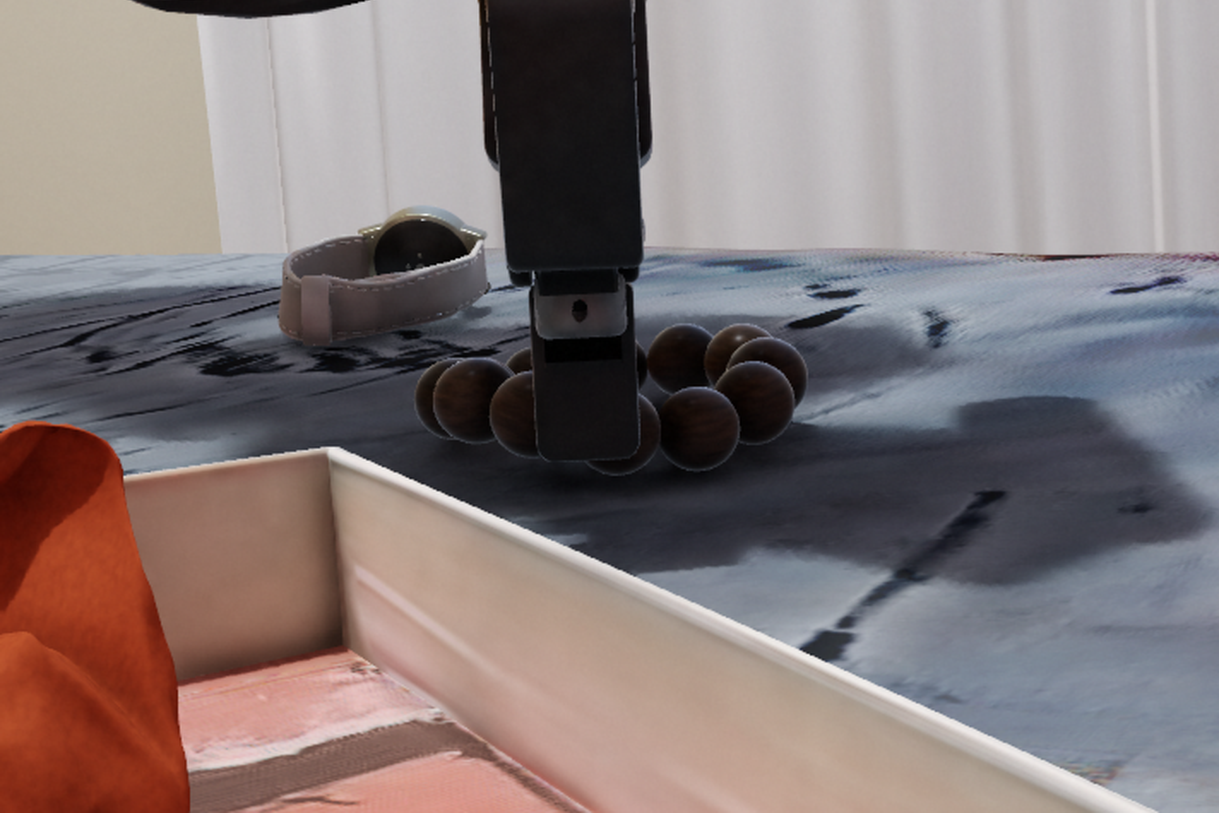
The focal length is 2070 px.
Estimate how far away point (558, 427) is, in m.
0.441
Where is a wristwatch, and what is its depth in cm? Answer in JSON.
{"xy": [406, 247], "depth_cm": 72.2}
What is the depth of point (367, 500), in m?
0.330
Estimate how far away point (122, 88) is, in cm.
225.1
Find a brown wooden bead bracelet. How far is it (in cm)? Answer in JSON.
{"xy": [745, 397], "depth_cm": 48.5}
